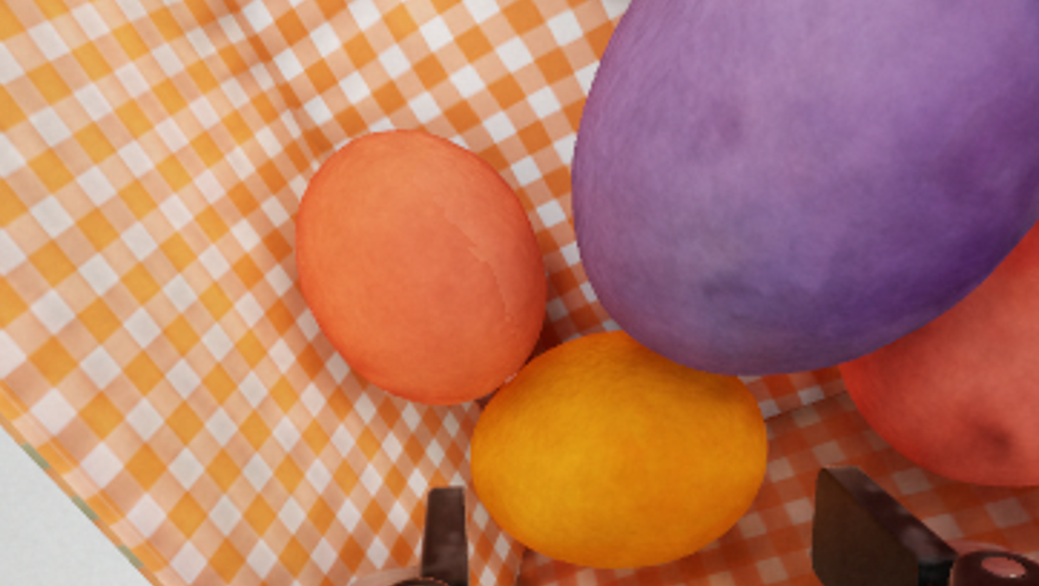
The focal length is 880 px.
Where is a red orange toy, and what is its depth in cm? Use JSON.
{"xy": [463, 280], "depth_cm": 14.9}
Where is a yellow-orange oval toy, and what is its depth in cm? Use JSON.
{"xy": [638, 461], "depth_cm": 15.8}
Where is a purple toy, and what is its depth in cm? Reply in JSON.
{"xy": [851, 81], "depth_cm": 10.2}
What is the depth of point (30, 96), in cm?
13.5
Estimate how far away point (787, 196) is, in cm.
11.0
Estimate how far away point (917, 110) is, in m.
0.10
